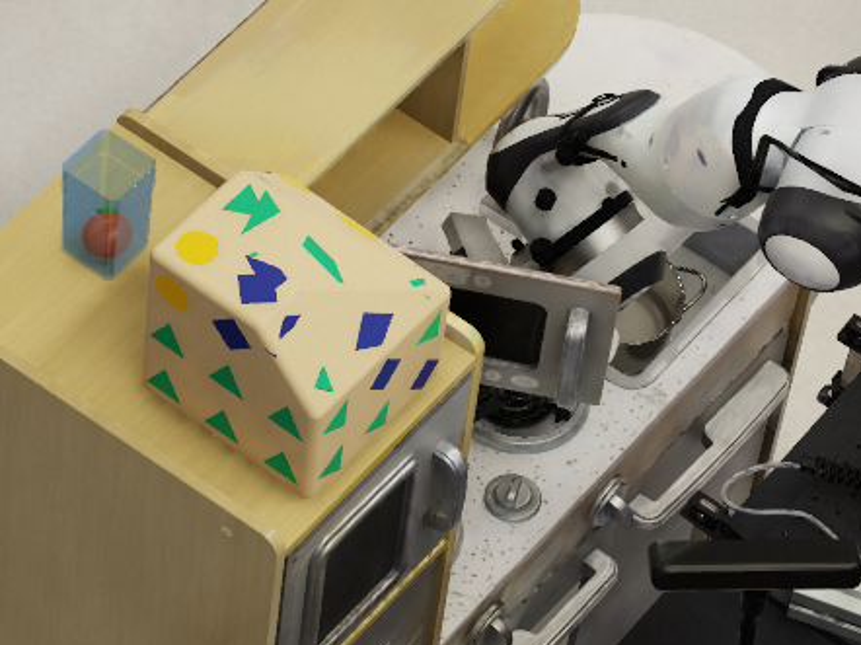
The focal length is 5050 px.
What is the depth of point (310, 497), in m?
4.089
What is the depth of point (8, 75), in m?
5.621
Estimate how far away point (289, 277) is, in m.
3.987
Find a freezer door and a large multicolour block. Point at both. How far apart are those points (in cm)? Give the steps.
Freezer door: at (369, 571), depth ≈ 426.8 cm
Large multicolour block: at (355, 316), depth ≈ 401.7 cm
Difference across the image ≈ 20.1 cm
Depth difference = 426.8 - 401.7 = 25.1 cm
Total distance = √(difference across the image² + depth difference²) = √(20.1² + 25.1²) = 32.2 cm
